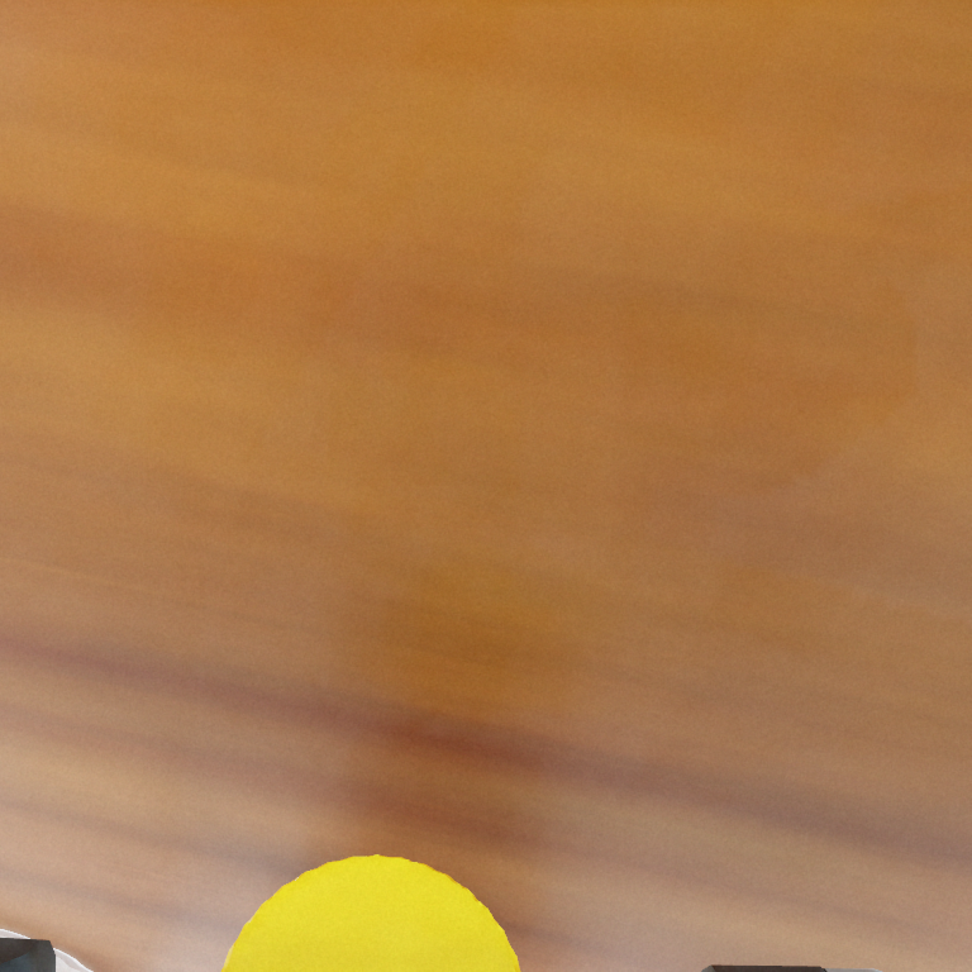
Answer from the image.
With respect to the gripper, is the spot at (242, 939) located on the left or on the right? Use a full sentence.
In the photo, the spot at (242, 939) is found to the left of the gripper.
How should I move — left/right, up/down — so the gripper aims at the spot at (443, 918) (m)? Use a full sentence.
Getting the TCP in line with the spot at (443, 918) takes 0.007m to the right and 0.006m up.
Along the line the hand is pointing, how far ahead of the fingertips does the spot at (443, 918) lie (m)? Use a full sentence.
Ignoring sideways offset, the spot at (443, 918) is ahead of the fingertips along the tool axis by 0.008m.
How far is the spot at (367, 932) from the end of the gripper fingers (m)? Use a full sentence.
Distance from the claw tips to the spot at (367, 932) is estimated at 0.009m.
